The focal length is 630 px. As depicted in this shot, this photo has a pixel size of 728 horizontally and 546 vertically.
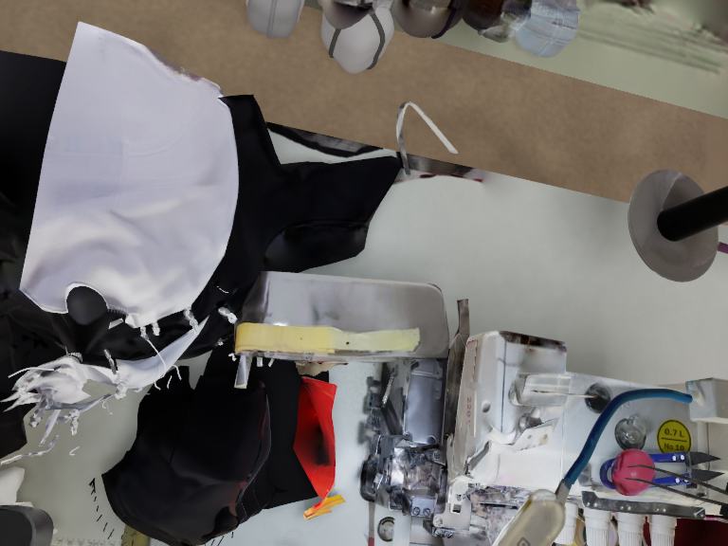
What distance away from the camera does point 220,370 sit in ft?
2.22

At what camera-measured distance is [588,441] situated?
0.46 meters

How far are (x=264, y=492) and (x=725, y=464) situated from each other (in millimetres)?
440

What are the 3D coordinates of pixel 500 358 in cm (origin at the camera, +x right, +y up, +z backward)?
(11.3, -7.1, -52.1)

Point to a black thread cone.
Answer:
[681, 214]

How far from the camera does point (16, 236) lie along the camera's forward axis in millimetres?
524

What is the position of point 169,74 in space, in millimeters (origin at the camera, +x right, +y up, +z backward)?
(-173, 176, -555)

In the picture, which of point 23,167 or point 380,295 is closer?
point 23,167

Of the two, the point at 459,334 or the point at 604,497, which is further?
the point at 459,334

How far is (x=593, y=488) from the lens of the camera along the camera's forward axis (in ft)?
1.69

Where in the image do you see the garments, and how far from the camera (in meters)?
[160,175], 0.494 meters

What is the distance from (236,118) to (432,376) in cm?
33.1

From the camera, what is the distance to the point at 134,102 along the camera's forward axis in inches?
19.92

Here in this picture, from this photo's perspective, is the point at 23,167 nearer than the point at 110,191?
No

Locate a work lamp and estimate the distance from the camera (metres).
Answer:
(525, 526), 0.423 metres

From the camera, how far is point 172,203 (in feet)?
1.66

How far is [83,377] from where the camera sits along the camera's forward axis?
1.572 ft

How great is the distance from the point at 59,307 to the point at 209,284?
0.15m

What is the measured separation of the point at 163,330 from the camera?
0.56 metres

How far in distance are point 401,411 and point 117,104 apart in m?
0.40
